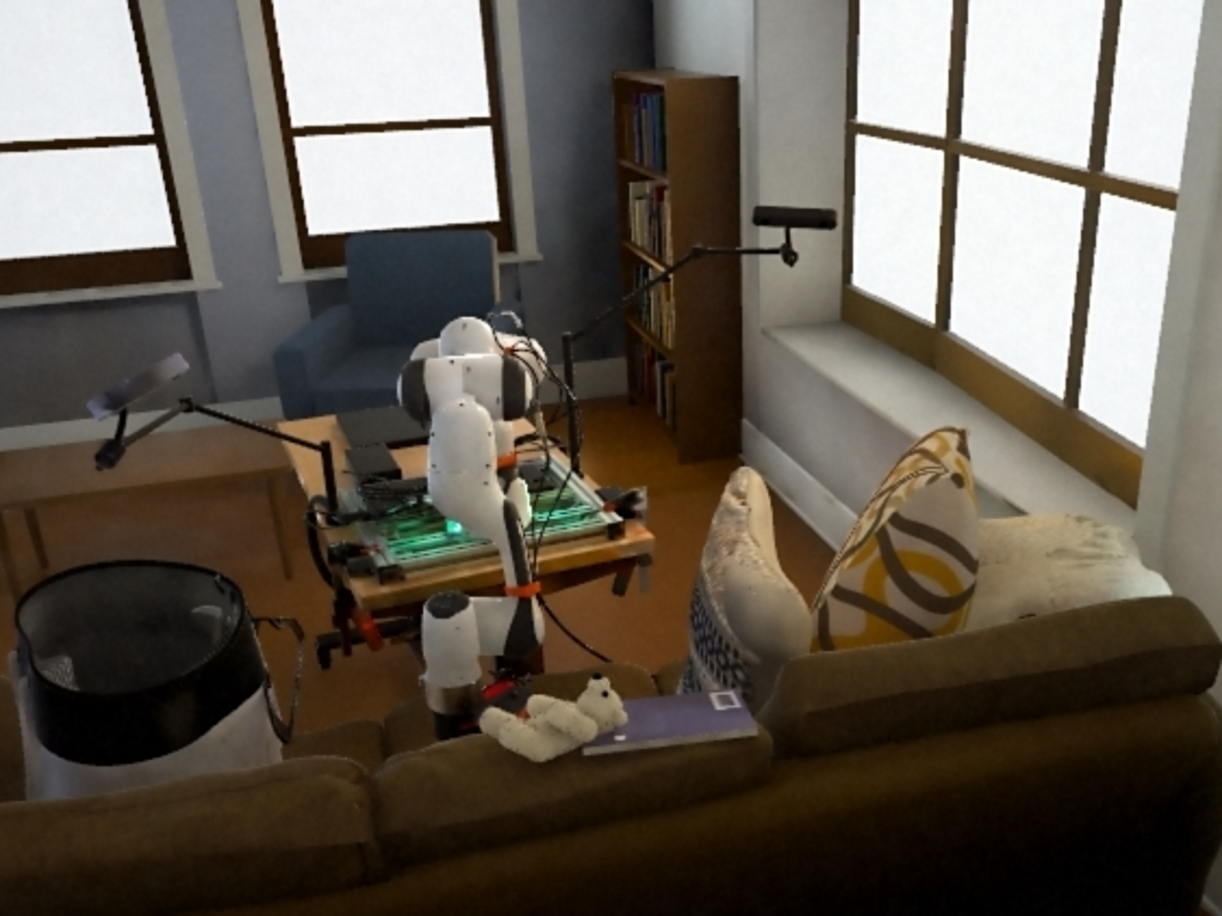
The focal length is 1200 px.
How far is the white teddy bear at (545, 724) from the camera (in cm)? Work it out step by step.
True size ≈ 17.0 cm
Endpoints: (499, 741), (620, 699)
Apparent size = √((620 - 499)² + (741 - 699)²) = 128 px
Depth = focal length · true size / apparent size = 1200 · 17.0 / 128 = 159.4 cm
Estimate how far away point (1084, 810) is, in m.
1.74
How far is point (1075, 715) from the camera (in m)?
1.75
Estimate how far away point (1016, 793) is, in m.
1.69
